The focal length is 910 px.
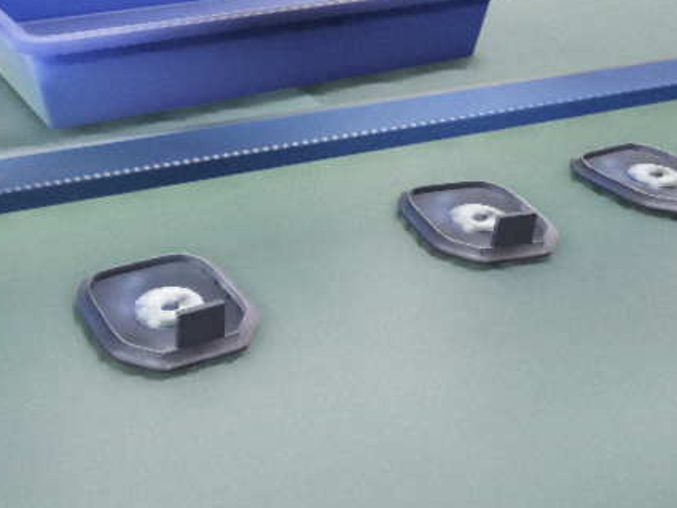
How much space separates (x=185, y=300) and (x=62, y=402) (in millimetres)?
67

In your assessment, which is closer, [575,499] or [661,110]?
[575,499]

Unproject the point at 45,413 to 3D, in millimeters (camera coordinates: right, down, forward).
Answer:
(-98, 53, 299)

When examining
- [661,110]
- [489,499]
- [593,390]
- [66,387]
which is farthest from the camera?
[661,110]

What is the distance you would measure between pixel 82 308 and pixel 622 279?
0.225 meters

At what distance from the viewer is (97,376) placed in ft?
1.044

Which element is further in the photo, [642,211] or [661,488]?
[642,211]

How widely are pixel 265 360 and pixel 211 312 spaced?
0.092 ft

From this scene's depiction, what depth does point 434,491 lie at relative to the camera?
0.285 meters

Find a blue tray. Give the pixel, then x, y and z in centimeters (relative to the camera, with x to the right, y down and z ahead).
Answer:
[64, 53], at (-13.9, -10.2, 44.7)

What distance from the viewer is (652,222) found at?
450 millimetres

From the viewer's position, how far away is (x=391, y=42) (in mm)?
579

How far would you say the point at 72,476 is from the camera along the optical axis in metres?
0.276

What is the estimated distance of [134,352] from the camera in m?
0.323

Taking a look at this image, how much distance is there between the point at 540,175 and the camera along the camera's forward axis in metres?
0.489

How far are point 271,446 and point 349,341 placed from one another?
65mm

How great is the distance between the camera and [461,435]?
30.8cm

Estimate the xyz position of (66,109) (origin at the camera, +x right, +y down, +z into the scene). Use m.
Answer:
(-0.147, -0.078, 0.476)
